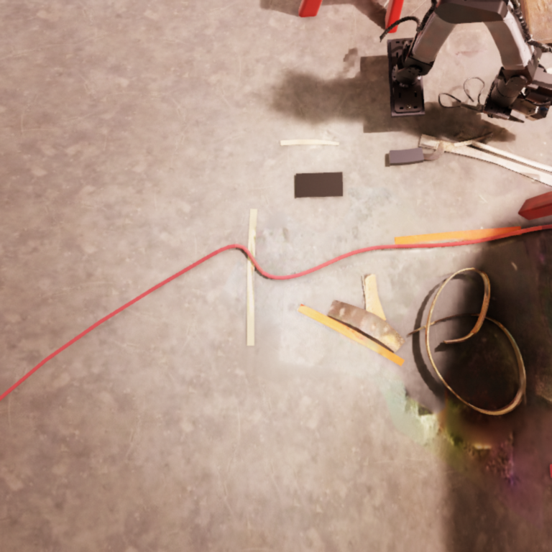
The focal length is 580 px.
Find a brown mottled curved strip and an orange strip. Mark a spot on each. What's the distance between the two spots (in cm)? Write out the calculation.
Brown mottled curved strip: at (351, 313), depth ≈ 152.7 cm
Orange strip: at (302, 307), depth ≈ 154.9 cm
Difference in the image plane ≈ 13.1 cm
Depth difference = 154.9 − 152.7 = 2.2 cm
Total distance = √(difference in the image plane² + depth difference²) = √(13.1² + 2.2²) = 13.3 cm
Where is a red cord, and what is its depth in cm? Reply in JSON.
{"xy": [356, 252], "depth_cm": 154.9}
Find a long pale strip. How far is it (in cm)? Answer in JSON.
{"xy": [517, 169], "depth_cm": 154.7}
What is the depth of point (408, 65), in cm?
138.1
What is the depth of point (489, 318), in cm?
149.1
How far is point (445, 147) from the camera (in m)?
1.566
